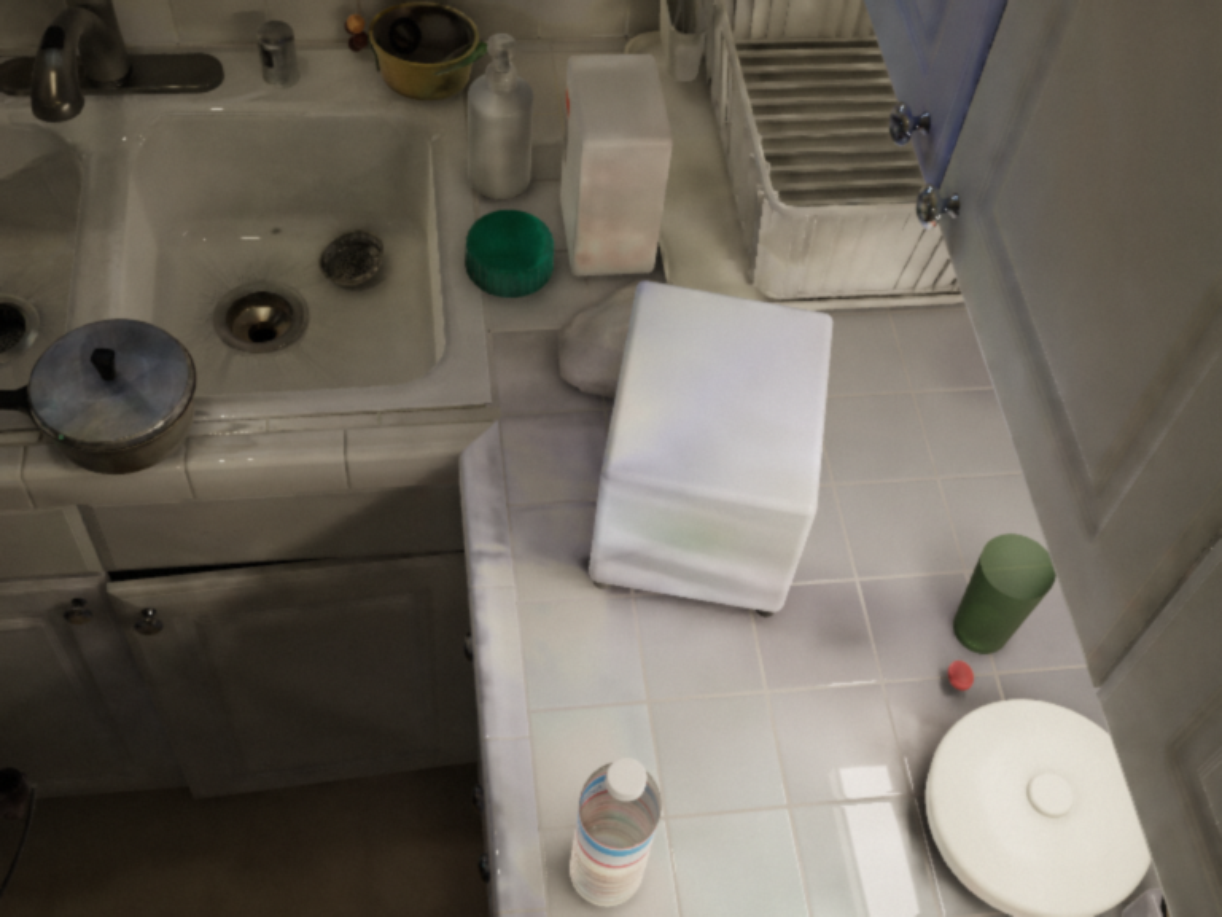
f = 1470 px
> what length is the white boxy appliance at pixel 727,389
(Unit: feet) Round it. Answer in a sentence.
The longest measurement of the white boxy appliance at pixel 727,389 is around 1 ft.
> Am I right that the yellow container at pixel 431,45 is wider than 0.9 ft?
No.
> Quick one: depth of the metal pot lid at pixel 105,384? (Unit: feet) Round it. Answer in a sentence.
The depth of the metal pot lid at pixel 105,384 is 5 ft.
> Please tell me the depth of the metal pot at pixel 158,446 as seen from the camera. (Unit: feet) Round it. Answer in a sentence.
In this image, the depth of the metal pot at pixel 158,446 is roughly 5 ft.
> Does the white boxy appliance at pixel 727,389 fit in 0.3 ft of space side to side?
No.
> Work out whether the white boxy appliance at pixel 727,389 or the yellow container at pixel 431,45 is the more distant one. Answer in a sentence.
Of the white boxy appliance at pixel 727,389 and the yellow container at pixel 431,45, the more distant from the viewpoint is the yellow container.
